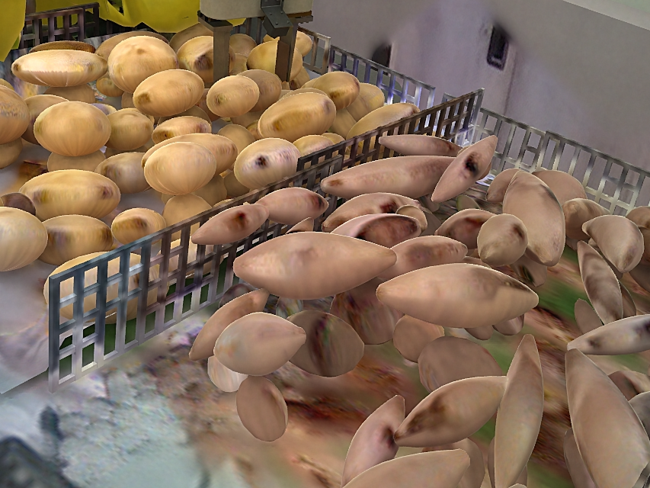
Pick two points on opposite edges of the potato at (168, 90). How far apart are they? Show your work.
Actual size ≈ 5.2 cm
Edge pixels: (163, 70), (174, 115)
Apparent size = √((174 - 163)² + (115 - 70)²) = 46 px
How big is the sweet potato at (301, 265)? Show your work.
Actual size ≈ 12.9 cm
Edge pixels: (233, 265), (393, 265)
Apparent size = 393 - 233 = 160 px
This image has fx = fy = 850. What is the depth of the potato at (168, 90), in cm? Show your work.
Depth = focal length × actual size / apparent size = 850 × 5.2 / 46 = 96.1 cm
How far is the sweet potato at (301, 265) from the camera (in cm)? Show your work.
Depth = focal length × actual size / apparent size = 850 × 12.9 / 160 = 68.5 cm
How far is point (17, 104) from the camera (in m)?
0.887
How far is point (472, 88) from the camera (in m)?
2.125
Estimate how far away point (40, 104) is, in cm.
95.3
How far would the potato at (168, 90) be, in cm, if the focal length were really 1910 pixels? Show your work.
Depth = focal length × actual size / apparent size = 1910 × 5.2 / 46 = 215.9 cm
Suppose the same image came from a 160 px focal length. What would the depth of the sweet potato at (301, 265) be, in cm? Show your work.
Depth = focal length × actual size / apparent size = 160 × 12.9 / 160 = 12.9 cm
